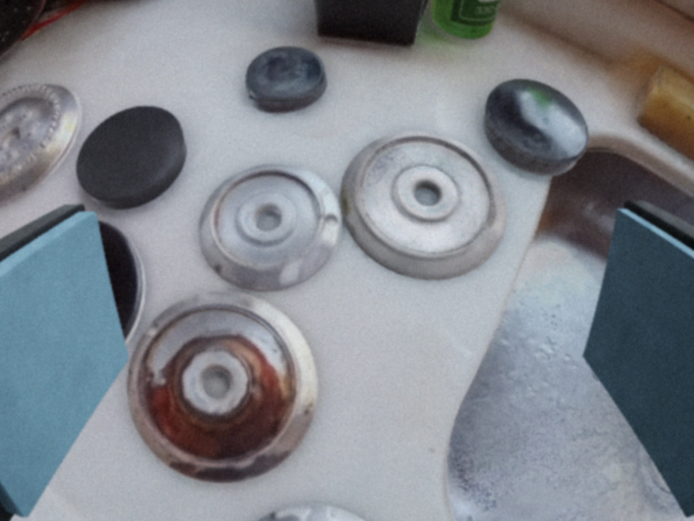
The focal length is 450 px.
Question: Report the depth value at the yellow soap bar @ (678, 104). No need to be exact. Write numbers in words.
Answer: Twenty-eight centimetres

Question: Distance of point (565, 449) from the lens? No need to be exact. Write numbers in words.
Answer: Thirty-five centimetres

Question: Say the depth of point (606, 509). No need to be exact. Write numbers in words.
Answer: Thirty-three centimetres

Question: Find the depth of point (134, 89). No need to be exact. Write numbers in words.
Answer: Thirty-three centimetres

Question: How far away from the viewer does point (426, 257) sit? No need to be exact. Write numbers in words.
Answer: Twenty-six centimetres

